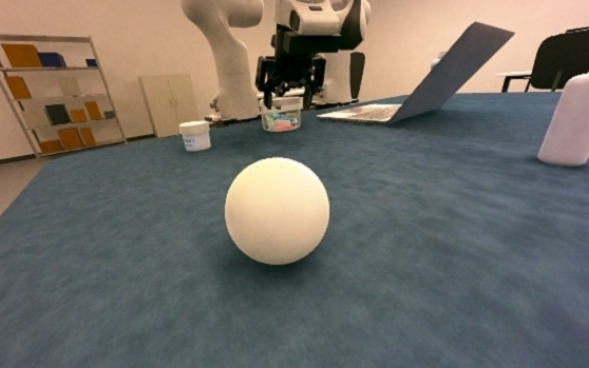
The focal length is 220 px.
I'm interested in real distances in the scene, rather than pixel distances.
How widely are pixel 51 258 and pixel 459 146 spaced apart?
0.480 m

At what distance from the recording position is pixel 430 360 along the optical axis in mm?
95

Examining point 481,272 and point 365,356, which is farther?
point 481,272

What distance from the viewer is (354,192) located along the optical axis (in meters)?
0.228

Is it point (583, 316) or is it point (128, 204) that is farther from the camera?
point (128, 204)

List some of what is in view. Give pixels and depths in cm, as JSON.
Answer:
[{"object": "white ball", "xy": [279, 215], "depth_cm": 10.9}, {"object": "small white squeeze bottle", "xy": [588, 90], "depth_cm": 23.2}, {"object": "small white jar", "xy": [200, 141], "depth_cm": 40.5}, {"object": "clear jar", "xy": [273, 117], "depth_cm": 51.4}, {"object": "laptop", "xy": [485, 47], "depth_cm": 48.0}]

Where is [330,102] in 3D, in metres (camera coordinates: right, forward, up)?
(0.154, 0.982, 0.360)

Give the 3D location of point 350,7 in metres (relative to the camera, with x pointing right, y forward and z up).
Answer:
(0.145, 0.578, 0.464)

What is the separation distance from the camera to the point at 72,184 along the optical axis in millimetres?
287

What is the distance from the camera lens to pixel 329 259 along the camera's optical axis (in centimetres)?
14.5

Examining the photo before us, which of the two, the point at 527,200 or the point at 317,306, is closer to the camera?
the point at 317,306

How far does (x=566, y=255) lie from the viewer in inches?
5.68

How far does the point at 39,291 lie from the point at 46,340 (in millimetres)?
45

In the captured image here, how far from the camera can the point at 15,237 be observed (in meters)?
0.177

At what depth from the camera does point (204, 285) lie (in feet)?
0.424

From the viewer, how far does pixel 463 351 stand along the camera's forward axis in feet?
0.322

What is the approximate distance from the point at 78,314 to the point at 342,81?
1045 mm
